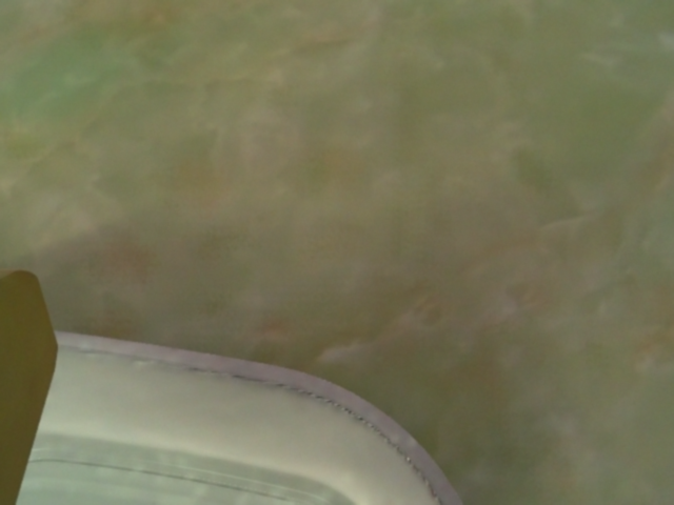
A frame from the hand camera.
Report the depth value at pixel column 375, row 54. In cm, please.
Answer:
About 26.2cm from the camera.
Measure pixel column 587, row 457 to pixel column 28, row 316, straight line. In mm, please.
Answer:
Around 166mm.
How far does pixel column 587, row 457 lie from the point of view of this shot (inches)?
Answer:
Roughly 7.6in from the viewpoint.
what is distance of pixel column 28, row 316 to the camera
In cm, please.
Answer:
That's 7.7cm.
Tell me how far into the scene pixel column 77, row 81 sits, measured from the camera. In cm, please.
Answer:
Its depth is about 26.4cm.
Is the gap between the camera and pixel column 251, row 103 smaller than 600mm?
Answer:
Yes
